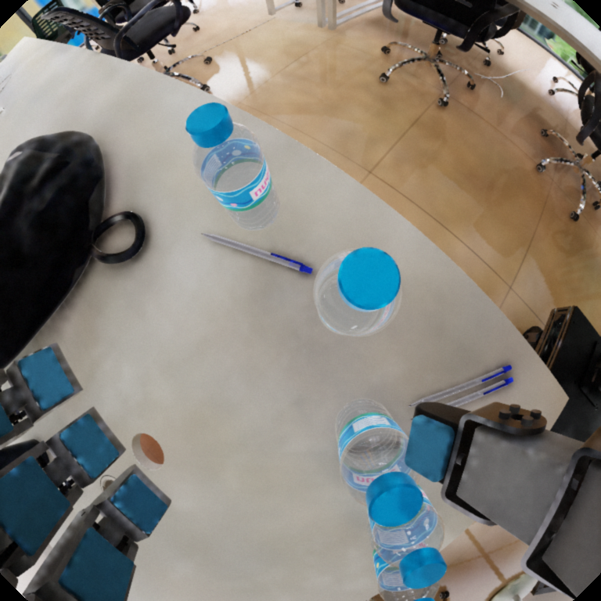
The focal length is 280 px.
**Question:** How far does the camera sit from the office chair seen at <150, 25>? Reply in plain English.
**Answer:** It's 76.0 cm away.

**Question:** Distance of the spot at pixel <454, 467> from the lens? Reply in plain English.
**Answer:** 7.1 cm.

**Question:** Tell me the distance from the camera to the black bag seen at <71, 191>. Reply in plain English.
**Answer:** 27.5 cm, roughly.

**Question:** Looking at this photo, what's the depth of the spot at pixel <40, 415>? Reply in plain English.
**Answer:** The spot at pixel <40, 415> sits about 6.8 cm away.

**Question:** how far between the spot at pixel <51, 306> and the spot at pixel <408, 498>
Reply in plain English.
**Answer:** I get 45.5 cm.

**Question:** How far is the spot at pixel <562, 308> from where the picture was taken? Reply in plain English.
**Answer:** 68.4 cm, roughly.

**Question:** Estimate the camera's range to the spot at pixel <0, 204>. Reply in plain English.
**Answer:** It's about 21.7 cm away.

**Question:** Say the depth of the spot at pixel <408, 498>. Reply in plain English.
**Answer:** 11.5 cm, roughly.

